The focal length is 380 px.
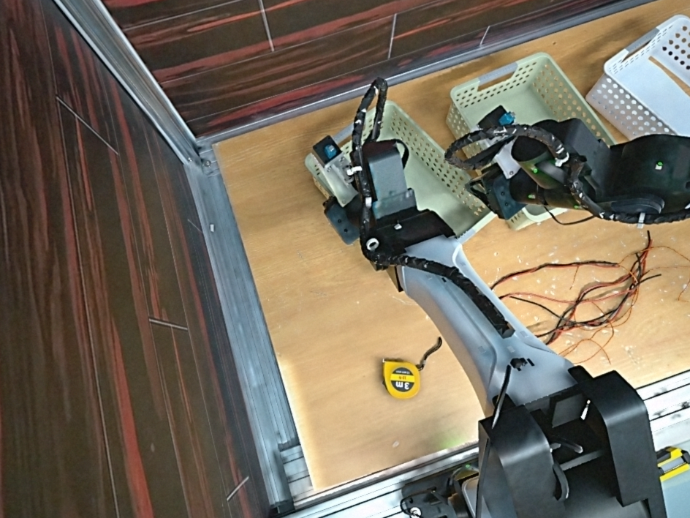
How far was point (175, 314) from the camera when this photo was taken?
0.505 metres

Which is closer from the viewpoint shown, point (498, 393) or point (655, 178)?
point (498, 393)

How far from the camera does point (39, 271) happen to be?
0.910ft

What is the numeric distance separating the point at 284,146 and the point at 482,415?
2.036 ft

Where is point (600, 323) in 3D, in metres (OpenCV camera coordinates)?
(0.436, 0.109, 0.673)

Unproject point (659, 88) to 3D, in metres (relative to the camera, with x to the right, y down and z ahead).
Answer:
(0.639, -0.348, 0.800)

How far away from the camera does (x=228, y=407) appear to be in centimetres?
59.4

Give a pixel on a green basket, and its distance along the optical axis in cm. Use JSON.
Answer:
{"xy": [461, 125], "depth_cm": 72.7}

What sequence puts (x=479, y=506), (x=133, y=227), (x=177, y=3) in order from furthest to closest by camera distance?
(x=177, y=3), (x=133, y=227), (x=479, y=506)

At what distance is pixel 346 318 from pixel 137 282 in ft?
1.198

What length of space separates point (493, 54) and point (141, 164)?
2.458ft

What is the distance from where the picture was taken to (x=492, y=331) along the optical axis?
28.4 cm

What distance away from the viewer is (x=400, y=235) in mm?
395

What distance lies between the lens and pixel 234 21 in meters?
0.587

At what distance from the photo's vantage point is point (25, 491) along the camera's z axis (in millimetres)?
212

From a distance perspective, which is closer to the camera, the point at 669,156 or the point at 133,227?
the point at 669,156

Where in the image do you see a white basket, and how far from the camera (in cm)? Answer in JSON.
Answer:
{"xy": [646, 89], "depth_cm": 80.0}

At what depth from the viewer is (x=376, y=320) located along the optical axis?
686 millimetres

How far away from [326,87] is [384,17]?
0.179m
